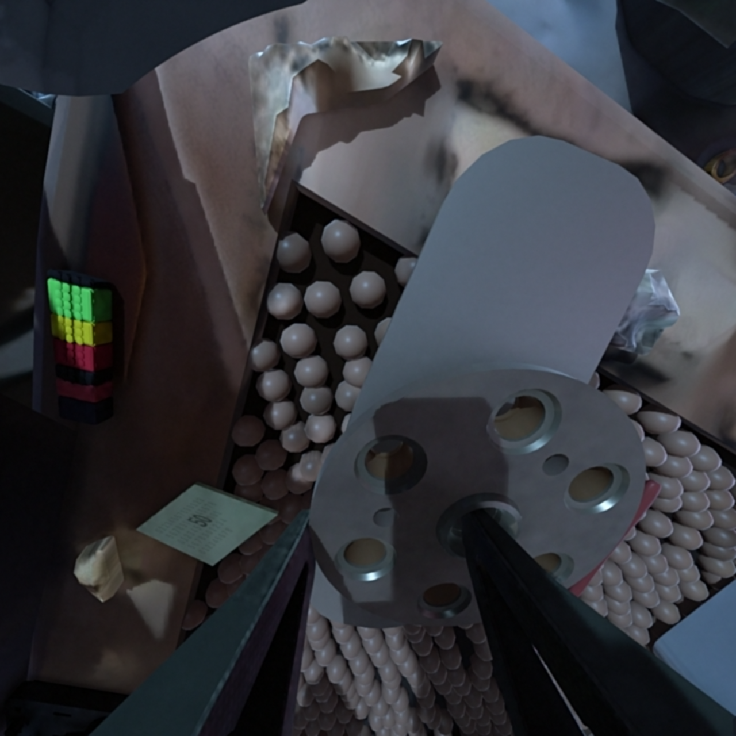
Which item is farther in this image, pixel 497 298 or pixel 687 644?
pixel 687 644

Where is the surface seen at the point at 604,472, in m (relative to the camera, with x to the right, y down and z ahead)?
(0.084, 0.037, 0.088)

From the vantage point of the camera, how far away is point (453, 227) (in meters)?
0.09

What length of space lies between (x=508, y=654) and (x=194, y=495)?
177mm

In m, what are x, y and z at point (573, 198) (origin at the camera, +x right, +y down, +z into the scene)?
(0.072, -0.059, 0.087)

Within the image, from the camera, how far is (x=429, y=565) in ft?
0.30

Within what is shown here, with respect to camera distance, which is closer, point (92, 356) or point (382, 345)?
point (382, 345)

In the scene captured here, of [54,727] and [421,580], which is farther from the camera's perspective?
[54,727]

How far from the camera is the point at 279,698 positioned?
60 mm

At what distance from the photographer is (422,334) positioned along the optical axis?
10.0 cm

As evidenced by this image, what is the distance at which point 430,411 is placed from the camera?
70 millimetres

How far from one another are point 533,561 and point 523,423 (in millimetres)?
38

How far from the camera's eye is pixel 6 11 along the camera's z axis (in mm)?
9

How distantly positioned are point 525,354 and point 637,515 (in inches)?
6.57

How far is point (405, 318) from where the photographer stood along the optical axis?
0.10 meters

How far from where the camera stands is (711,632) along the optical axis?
199mm

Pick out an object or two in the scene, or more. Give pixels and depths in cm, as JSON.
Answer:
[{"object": "pale green paper", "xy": [204, 510], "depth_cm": 16.4}, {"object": "grey metal disc", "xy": [566, 474], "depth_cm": 8.1}, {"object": "multicoloured striped block", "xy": [84, 357], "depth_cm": 12.3}]
